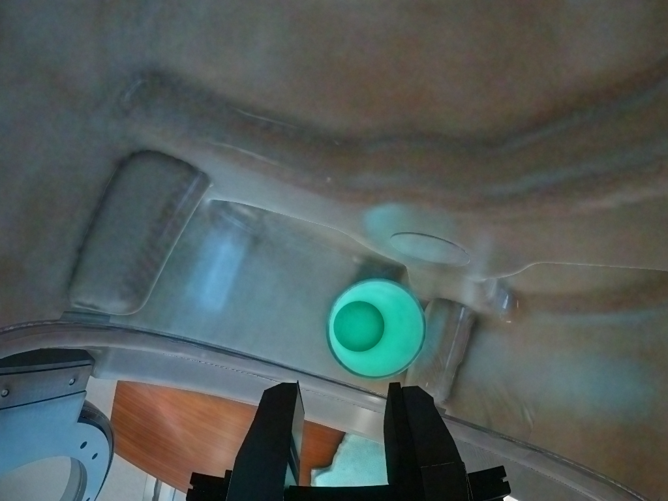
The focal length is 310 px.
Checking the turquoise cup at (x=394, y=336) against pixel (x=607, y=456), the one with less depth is pixel (x=607, y=456).
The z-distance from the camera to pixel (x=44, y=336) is 0.069 metres.
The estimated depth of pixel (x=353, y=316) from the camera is 0.205 metres.
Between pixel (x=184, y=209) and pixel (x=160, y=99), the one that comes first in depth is pixel (x=160, y=99).
